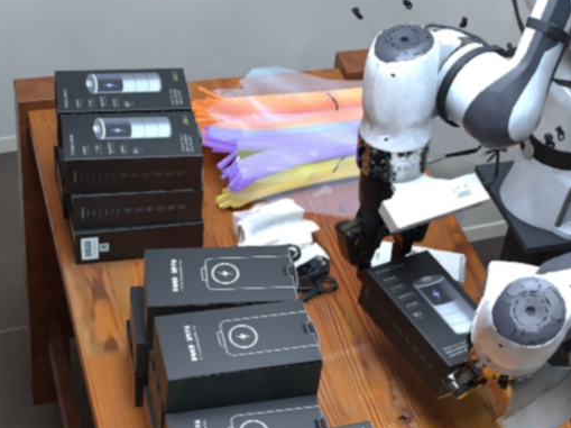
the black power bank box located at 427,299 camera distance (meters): 1.65
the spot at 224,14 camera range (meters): 3.12
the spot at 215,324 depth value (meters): 1.53
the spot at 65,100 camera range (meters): 1.82
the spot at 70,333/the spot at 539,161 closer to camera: spot at 539,161
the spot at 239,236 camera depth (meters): 1.89
